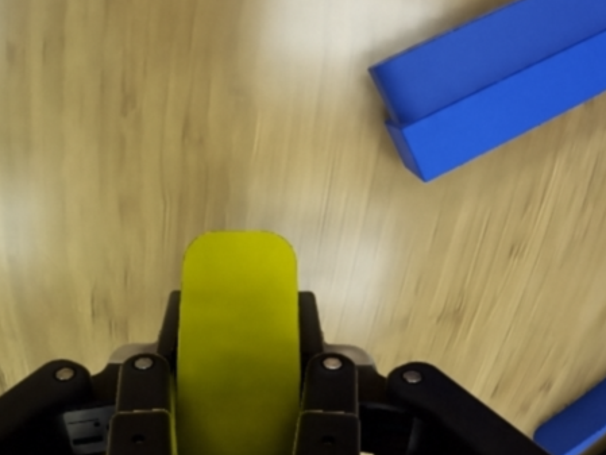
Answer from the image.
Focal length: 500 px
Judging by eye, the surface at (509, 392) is 24.8 centimeters from the camera.
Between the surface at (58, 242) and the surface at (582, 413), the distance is 29.0 centimeters.
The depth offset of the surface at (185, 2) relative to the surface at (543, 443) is -9.4 centimeters.
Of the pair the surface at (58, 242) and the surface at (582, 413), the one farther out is the surface at (582, 413).
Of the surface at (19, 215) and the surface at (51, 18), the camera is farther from the surface at (19, 215).
